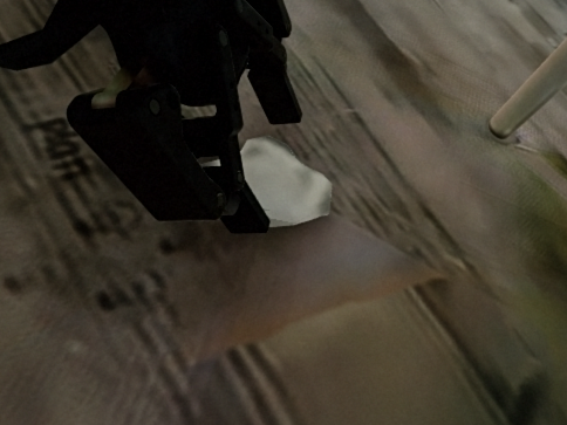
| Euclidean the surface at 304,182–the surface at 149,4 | 5.2 inches |
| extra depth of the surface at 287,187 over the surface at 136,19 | 4.1 inches |
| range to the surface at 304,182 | 10.5 inches |
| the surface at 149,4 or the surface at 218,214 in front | the surface at 149,4 |
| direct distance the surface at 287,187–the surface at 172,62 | 4.3 inches |
